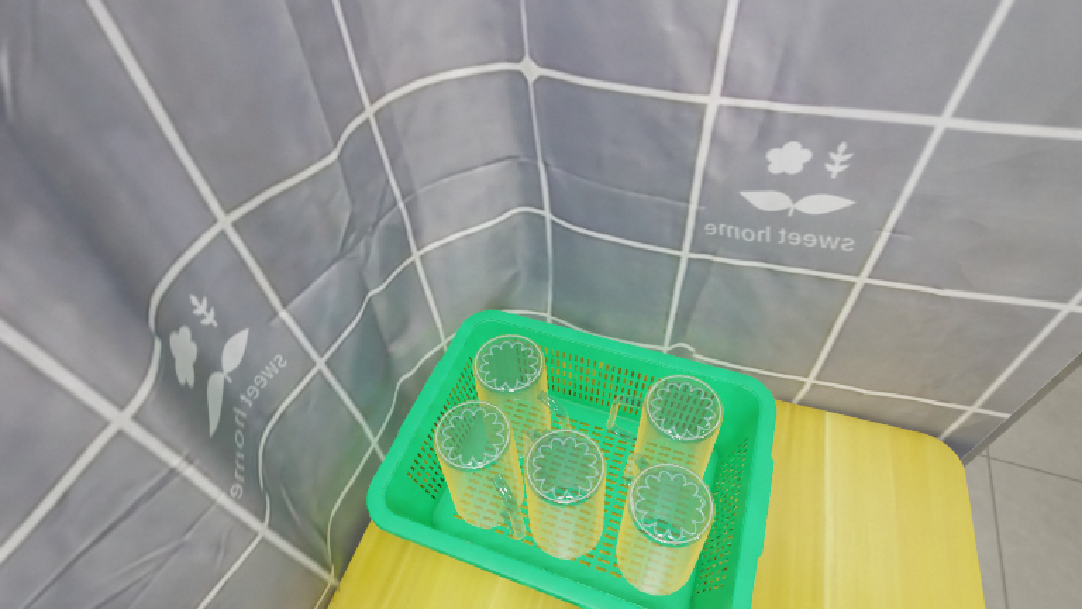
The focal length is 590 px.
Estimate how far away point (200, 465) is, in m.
0.35
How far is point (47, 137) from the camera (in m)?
0.28
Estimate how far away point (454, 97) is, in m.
0.51
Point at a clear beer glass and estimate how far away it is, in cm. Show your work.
Location: (490, 472)
Opposite edges: (445, 479), (519, 464)
Size in pixels = √((519 − 445)² + (479 − 464)²) = 76 px
True size ≈ 7.2 cm
Depth = focal length × true size ÷ size in pixels = 590 × 7.2 ÷ 76 = 55.9 cm
